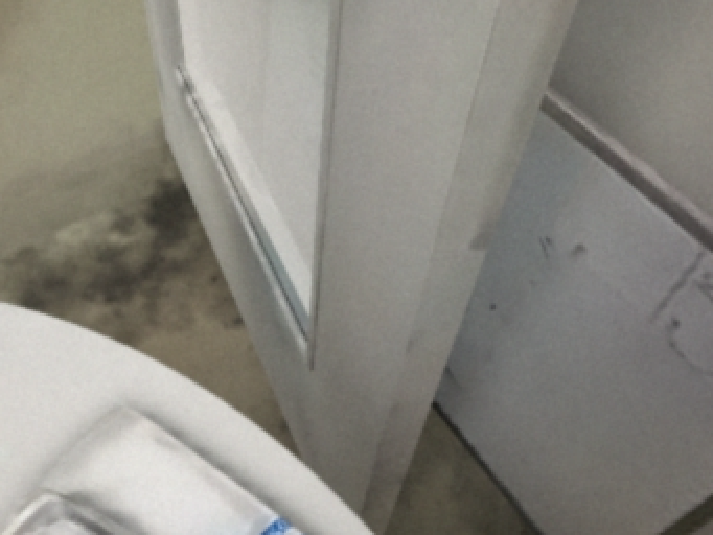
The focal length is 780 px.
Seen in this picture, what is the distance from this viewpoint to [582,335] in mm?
920

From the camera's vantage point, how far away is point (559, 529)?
1.099 metres

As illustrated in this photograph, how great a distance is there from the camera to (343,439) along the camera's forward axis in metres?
0.889

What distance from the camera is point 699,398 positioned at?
2.681ft

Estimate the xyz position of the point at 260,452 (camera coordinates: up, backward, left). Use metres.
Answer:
(-0.106, -0.432, 0.057)

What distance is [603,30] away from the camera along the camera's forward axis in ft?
2.572

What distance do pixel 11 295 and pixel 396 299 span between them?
0.964 m

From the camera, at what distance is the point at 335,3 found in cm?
55.0

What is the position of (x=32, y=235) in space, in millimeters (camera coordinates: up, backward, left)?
(62, -1407, 622)

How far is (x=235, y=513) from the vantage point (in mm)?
387

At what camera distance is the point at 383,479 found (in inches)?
33.40

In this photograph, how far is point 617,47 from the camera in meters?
0.777

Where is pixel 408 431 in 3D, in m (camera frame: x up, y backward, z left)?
(-0.161, -0.765, -0.043)
